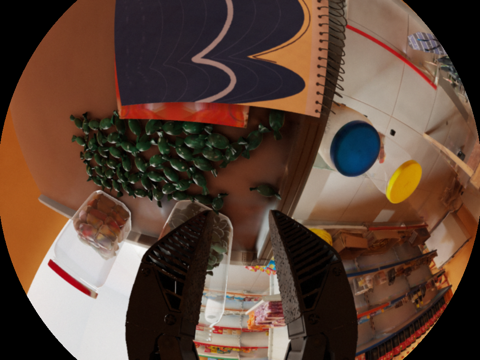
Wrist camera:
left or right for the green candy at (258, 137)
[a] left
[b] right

[b]

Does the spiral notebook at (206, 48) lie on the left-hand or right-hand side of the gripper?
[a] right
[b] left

[b]

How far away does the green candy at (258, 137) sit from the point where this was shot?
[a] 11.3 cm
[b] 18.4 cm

[b]

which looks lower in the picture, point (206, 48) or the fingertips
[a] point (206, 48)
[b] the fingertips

[b]

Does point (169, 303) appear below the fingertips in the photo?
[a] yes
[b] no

[a]

